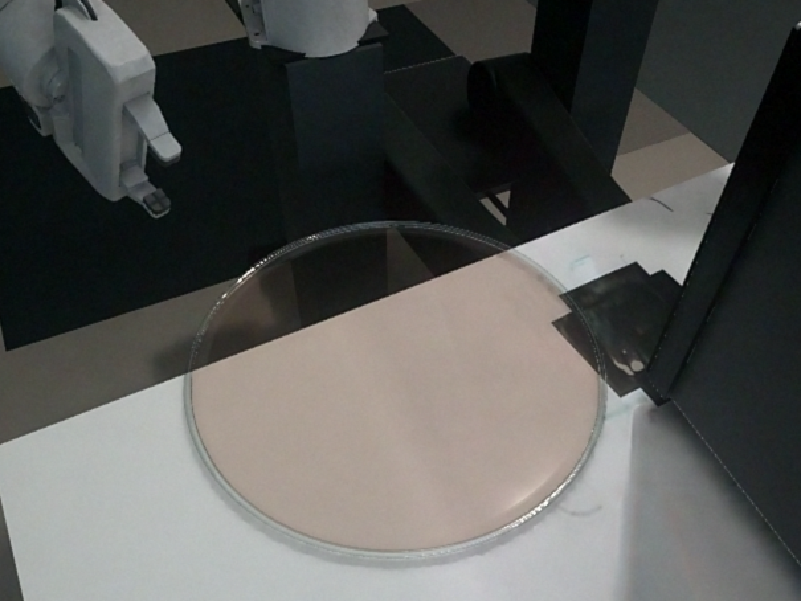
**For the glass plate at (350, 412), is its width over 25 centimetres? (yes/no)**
yes

